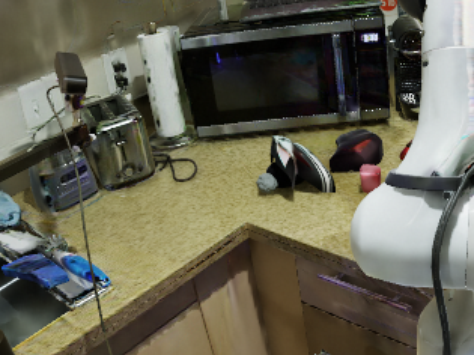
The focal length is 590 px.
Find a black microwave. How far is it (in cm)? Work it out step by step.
Position in the image: (295, 59)
Endpoints: (185, 74), (386, 54)
Size in pixels = √((386 − 185)² + (74 − 54)²) = 202 px
Physical size ≈ 50.7 cm
Distance from the camera = focal length × physical size ÷ size in pixels = 590 × 50.7 ÷ 202 = 148.1 cm
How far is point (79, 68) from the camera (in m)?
0.88
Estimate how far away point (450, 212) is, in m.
0.54
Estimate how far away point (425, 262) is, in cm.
56.9
